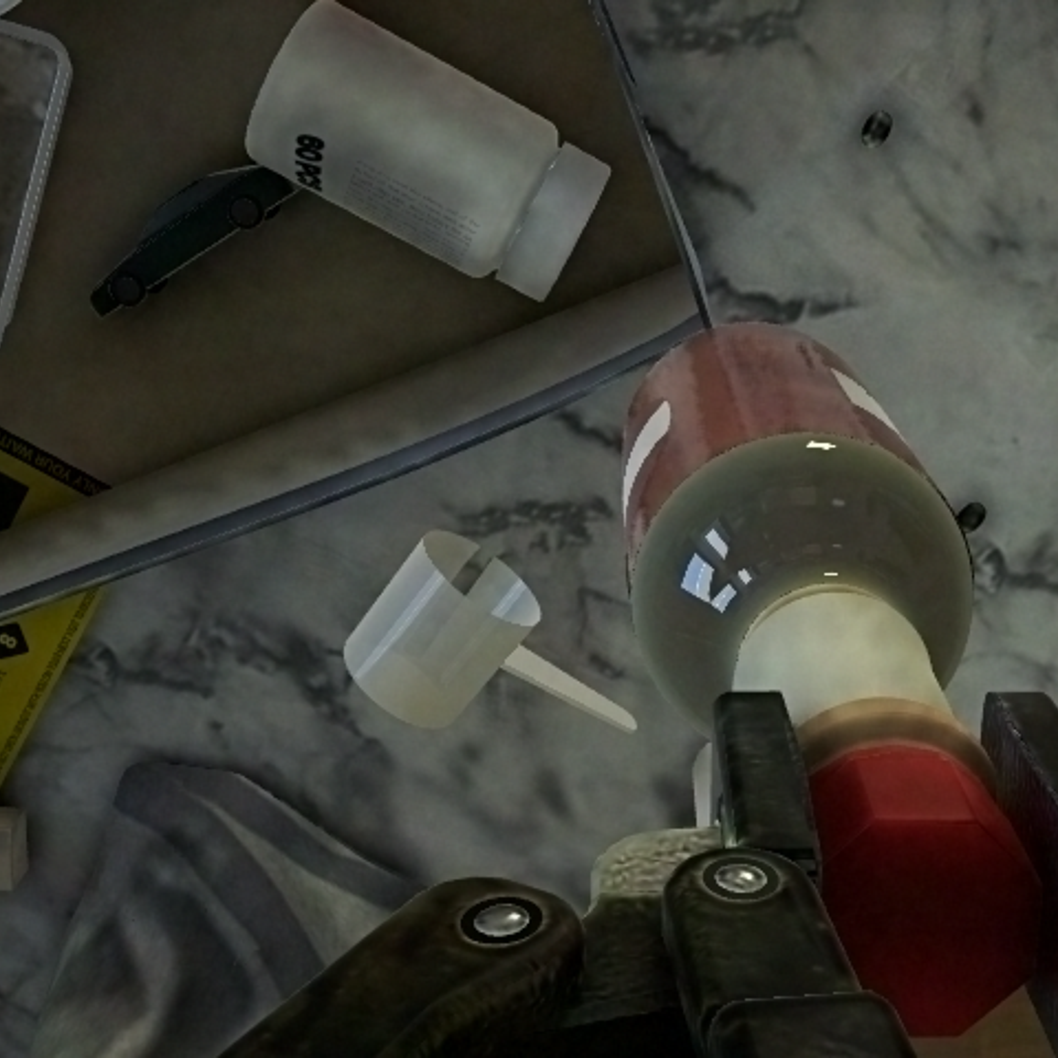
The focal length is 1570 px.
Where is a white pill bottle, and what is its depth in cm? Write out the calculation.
Location: (325, 122)
Opposite edges: (270, 68), (530, 207)
Span in pixels = √((530 - 270)² + (207 - 68)²) = 295 px
Physical span ≈ 7.8 cm
Depth = focal length × physical span / span in pixels = 1570 × 7.8 / 295 = 41.5 cm
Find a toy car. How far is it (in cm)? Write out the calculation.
Location: (206, 203)
Opposite edges: (166, 201), (200, 253)
Span in pixels = √((200 - 166)² + (253 - 201)²) = 62 px
Physical span ≈ 1.8 cm
Depth = focal length × physical span / span in pixels = 1570 × 1.8 / 62 = 45.6 cm
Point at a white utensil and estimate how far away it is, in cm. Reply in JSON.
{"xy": [439, 662], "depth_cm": 49.0}
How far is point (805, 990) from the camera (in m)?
0.106
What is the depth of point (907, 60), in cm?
48.0
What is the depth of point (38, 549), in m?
0.462
